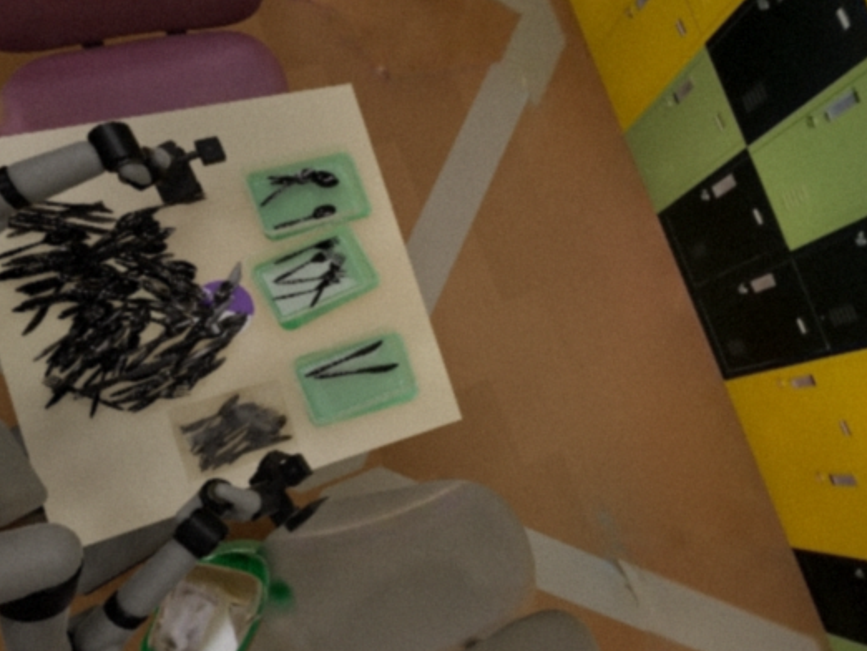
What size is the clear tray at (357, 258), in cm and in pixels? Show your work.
Actual size ≈ 23.3 cm
Edge pixels: (257, 292), (363, 246)
Size in the image = √((363 − 257)² + (292 − 246)²) = 116 px
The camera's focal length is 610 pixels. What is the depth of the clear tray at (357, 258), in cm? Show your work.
Depth = focal length × actual size / size in the image = 610 × 23.3 / 116 = 122.5 cm
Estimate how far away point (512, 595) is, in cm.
160.8
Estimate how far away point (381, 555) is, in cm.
154.3
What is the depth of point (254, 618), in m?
1.297
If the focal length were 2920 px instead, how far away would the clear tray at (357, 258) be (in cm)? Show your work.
Depth = focal length × actual size / size in the image = 2920 × 23.3 / 116 = 586.5 cm
